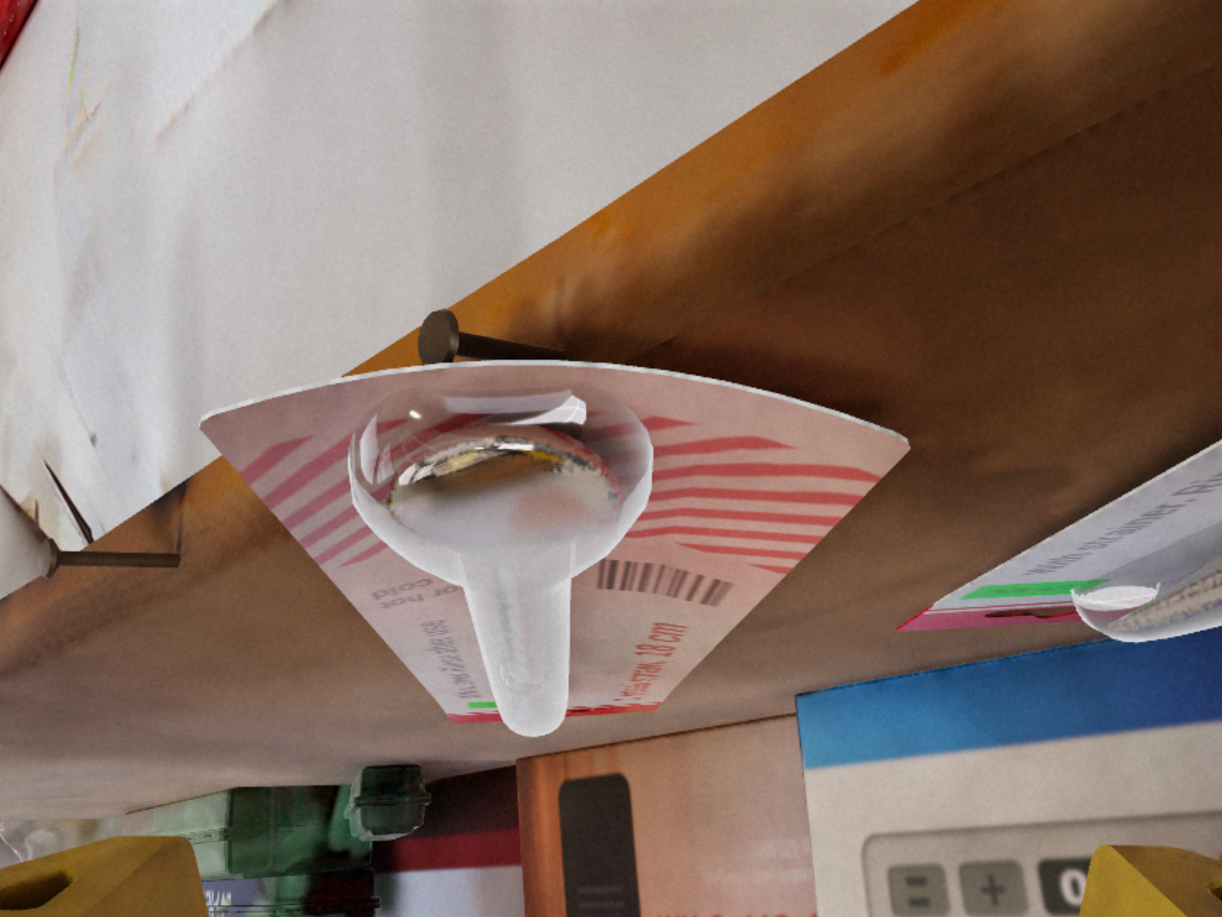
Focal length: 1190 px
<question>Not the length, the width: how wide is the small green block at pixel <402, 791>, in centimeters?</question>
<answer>It measures about 3 cm.</answer>
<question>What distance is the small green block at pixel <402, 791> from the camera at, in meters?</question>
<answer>0.44 m from the camera.</answer>
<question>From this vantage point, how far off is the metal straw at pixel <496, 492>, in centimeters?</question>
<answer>About 10 cm from the camera.</answer>
